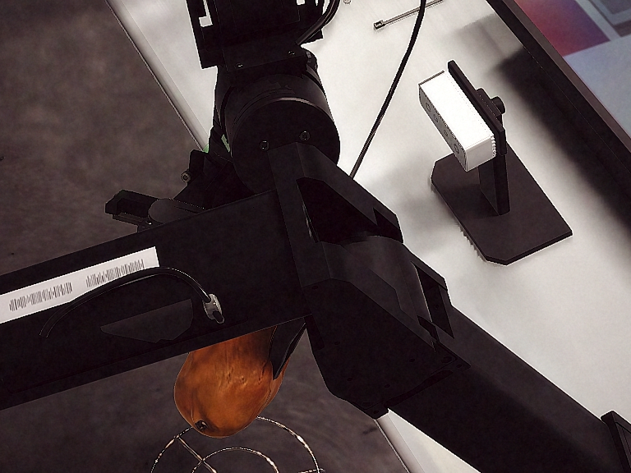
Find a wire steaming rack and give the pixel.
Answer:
[172, 441]

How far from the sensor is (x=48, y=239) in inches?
75.76

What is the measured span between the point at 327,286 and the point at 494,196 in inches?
21.92

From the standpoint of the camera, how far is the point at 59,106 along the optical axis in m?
2.00

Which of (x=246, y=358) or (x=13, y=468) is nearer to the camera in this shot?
(x=246, y=358)

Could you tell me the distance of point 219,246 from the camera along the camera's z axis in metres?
1.36

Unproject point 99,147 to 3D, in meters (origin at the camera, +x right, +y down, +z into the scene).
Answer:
(-0.150, -0.062, 1.970)

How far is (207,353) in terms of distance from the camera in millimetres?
1681

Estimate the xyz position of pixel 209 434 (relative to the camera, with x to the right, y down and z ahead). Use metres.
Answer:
(-0.063, 0.118, 1.681)

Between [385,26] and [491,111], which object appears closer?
[491,111]

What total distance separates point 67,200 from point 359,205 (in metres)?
0.57

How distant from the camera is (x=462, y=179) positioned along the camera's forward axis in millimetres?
1911

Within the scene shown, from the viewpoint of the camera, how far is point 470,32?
199.3 centimetres

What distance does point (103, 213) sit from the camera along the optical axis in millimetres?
1934

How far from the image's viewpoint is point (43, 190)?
1.95 m

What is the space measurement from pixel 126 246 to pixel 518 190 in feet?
1.88

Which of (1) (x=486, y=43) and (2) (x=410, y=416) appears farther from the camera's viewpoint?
(1) (x=486, y=43)

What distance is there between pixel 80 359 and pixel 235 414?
0.31 m
